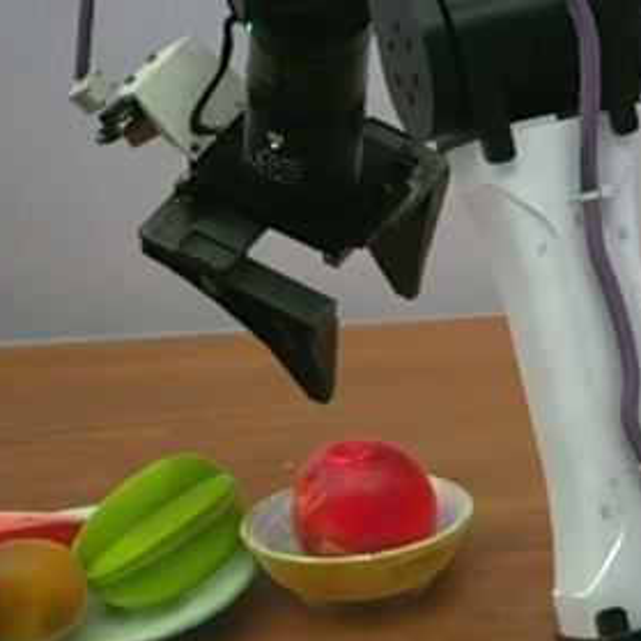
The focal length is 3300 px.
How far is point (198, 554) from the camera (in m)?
1.699
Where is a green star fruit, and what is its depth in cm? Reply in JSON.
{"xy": [152, 536], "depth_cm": 167.4}
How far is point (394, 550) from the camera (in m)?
1.673
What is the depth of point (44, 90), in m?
2.029
